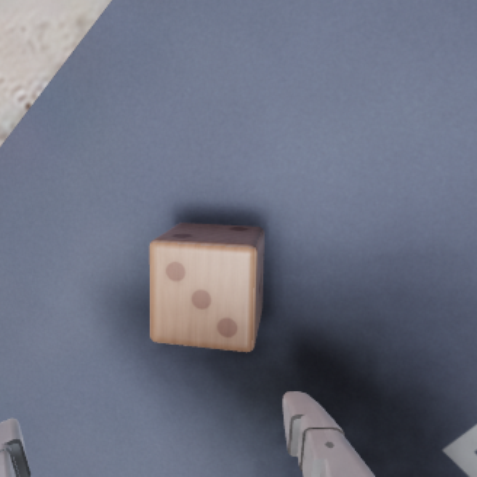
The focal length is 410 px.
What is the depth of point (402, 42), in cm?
12.0
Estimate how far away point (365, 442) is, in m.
0.14
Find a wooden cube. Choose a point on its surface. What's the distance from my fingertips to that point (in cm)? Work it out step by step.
Where the fingertips would meet: pixel (227, 401), depth: about 9.7 cm
Wooden cube: pixel (210, 266), depth: about 10.8 cm
Forward = object depth - fingertip depth = 10.8 - 9.7 = 1.1 cm
Right of the fingertips: about -0.4 cm
Down from the fingertips: about -3.0 cm
Total distance = sqrt(forward^2 + right^2 + down^2) = sqrt(1.1^2 + (-0.4)^2 + (-3.0)^2) = 3.2 cm
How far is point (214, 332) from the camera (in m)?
0.11
